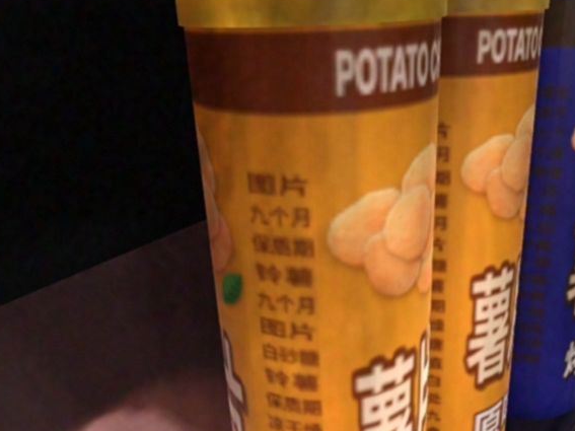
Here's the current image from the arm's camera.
Is the point at column 175, row 169 nearer the camera than the orange chip can at column 330, row 186, or is it the reverse? Reply in plain English.
=> The orange chip can at column 330, row 186 is closest.
Distance from camera to the point at column 156, row 63 minus distance to the point at column 267, row 19: what is it? Give it in mm. Reply in plain English.
=> Approximately 371 mm.
Estimate the distance between the camera and the point at column 558, row 339. Give it in mm. Reply in plain English.
=> It's 284 mm away.
Distance of the point at column 181, row 259 from camera < 300 mm? True or false?
=> false
